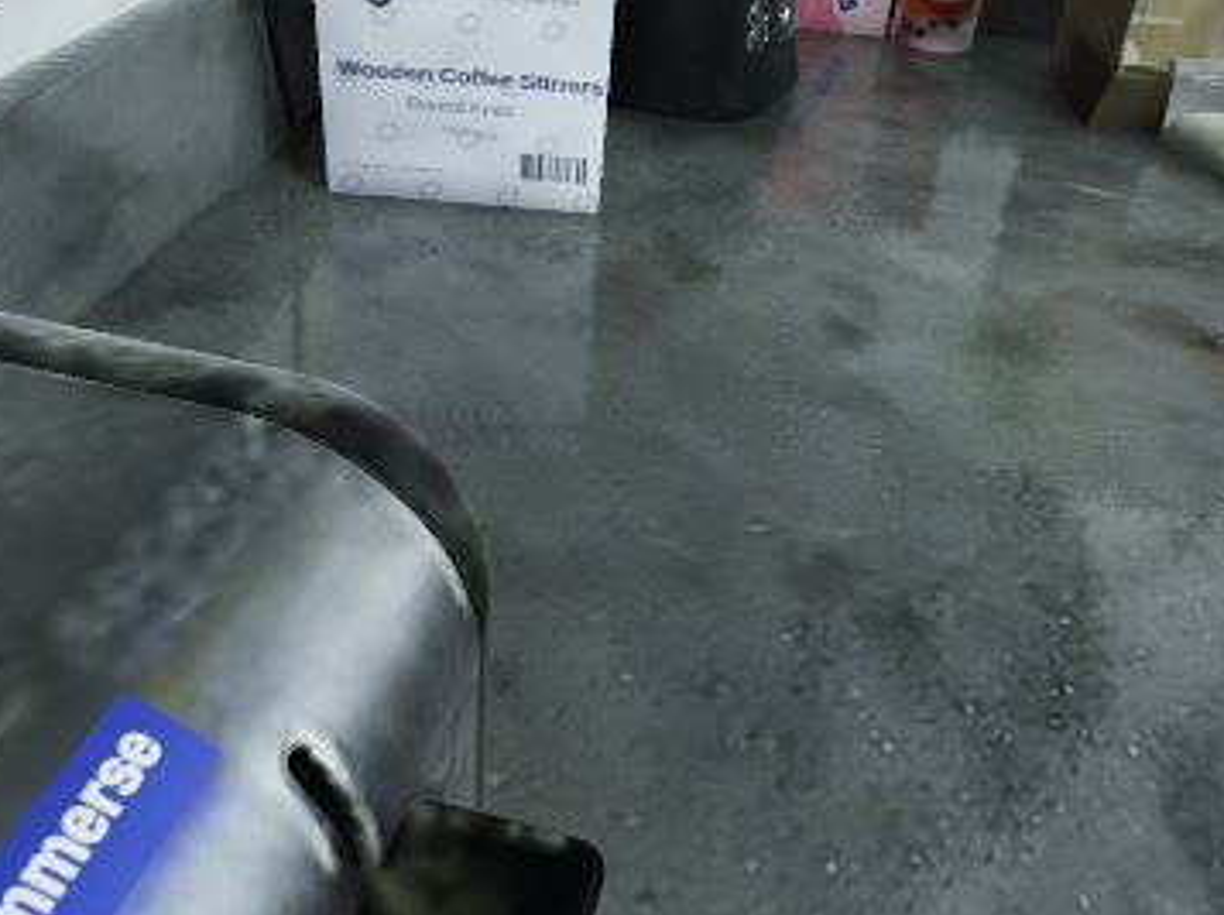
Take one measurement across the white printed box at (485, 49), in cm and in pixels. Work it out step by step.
Real size: about 14.2 cm
Edge pixels: (319, 36), (609, 60)
Apparent size = sqrt((609 - 319)^2 + (60 - 36)^2) = 291 px
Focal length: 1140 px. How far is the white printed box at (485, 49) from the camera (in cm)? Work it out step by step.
Depth = focal length * real size / apparent size = 1140 * 14.2 / 291 = 55.6 cm
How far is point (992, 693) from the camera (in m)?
0.38
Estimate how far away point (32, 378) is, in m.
0.17
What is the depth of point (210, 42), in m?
0.55
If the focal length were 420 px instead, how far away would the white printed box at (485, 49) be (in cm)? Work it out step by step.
Depth = focal length * real size / apparent size = 420 * 14.2 / 291 = 20.5 cm
